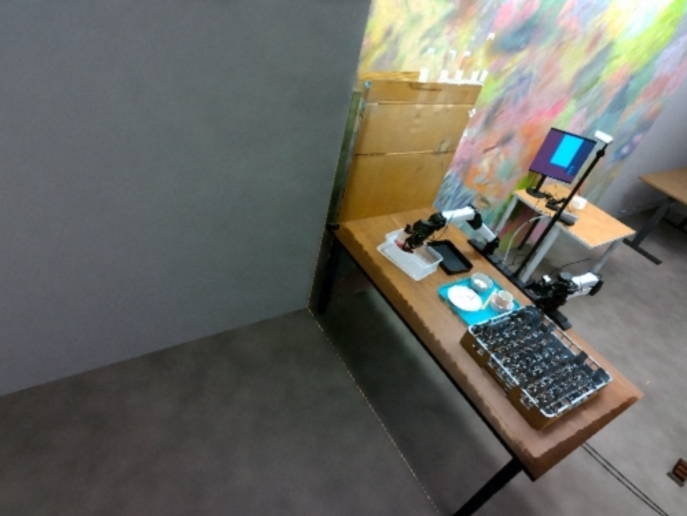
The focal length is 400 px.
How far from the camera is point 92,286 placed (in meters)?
1.921

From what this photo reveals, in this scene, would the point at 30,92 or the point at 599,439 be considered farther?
the point at 599,439

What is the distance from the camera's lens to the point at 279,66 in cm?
170.4

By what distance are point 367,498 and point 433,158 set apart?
1.971 metres

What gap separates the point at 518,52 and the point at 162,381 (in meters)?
2.807

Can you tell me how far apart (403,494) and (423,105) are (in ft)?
6.814

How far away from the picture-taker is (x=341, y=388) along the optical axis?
2474mm

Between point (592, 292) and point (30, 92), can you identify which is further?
point (592, 292)

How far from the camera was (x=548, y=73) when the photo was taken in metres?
2.635

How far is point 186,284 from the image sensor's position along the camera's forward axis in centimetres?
220.5

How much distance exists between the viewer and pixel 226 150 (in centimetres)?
182.3

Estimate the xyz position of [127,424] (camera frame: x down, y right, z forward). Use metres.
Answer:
(0.855, -1.113, 2.067)

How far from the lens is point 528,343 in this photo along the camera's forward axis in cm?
197.5

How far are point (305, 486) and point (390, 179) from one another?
5.770ft

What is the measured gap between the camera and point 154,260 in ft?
6.576

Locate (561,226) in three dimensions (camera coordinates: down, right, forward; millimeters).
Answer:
(-241, 1665, 3070)

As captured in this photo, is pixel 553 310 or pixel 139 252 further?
pixel 553 310
